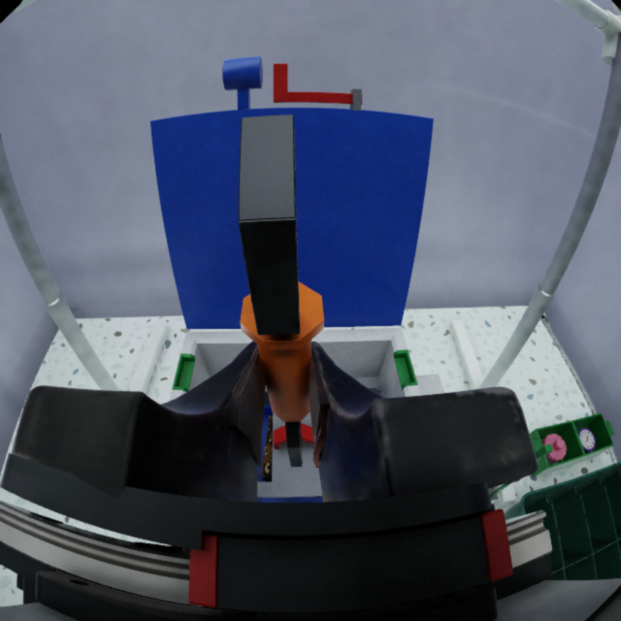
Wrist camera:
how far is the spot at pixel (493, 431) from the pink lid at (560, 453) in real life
54.1 cm
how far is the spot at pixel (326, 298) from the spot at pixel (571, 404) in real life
55.3 cm
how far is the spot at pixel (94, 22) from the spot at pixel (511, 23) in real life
58.6 cm
